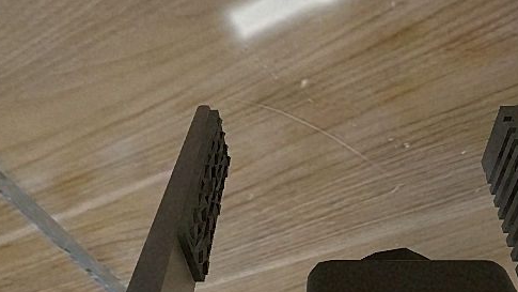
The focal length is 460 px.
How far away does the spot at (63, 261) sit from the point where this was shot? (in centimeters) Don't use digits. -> thirty-eight centimetres
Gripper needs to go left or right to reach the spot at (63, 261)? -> left
